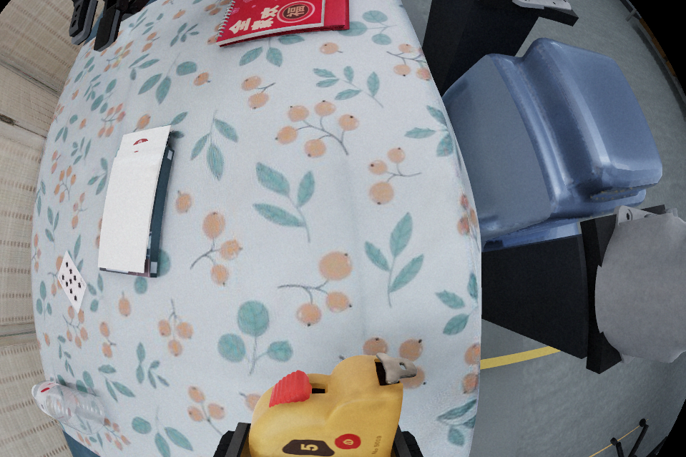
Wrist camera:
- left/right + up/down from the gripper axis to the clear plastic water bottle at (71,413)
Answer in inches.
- Left 13.1 in; down 5.3 in
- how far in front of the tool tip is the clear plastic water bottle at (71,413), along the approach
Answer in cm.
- 8.0 cm
